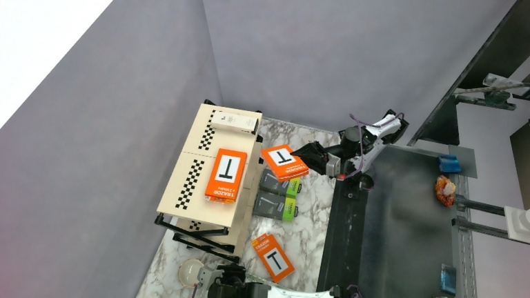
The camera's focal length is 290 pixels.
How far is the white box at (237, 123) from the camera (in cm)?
109.1
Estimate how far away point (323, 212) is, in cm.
139.4
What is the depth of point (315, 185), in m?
1.466
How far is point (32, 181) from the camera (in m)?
0.616
